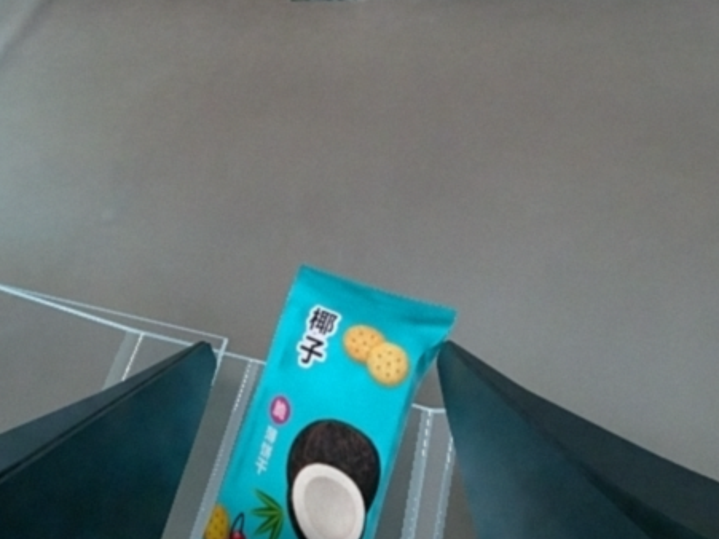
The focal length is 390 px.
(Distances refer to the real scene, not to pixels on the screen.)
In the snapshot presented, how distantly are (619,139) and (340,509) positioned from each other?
0.872 ft

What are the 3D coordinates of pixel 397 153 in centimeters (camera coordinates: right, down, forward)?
(2.8, -8.9, 28.4)

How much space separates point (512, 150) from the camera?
0.264 metres

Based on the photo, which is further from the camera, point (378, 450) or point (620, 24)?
point (620, 24)

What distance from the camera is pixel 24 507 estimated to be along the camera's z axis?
5.2 cm

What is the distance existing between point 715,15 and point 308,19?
0.316 meters

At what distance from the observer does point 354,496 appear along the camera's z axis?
109mm

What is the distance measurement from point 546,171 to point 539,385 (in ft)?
0.435

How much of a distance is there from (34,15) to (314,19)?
1.433 feet

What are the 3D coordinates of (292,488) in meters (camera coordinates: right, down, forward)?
(-0.019, 0.059, 0.114)

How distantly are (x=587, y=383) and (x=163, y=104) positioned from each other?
1.355ft

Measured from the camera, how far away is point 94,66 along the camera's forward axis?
411 mm

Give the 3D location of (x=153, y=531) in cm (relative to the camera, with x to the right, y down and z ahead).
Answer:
(-4.4, 5.4, 8.8)

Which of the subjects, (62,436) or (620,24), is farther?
(620,24)

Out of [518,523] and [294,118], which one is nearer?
[518,523]

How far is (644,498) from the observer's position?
0.045m

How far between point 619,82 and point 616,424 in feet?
0.712

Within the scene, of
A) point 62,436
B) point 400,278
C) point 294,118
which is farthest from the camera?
point 294,118

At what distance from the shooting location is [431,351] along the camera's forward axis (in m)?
0.137

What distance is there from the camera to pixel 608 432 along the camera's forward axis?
61mm

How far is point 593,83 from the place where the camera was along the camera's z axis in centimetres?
26.3

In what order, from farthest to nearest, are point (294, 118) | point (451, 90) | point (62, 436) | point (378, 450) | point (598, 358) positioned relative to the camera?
1. point (294, 118)
2. point (451, 90)
3. point (598, 358)
4. point (378, 450)
5. point (62, 436)

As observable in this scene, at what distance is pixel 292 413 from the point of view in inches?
4.72
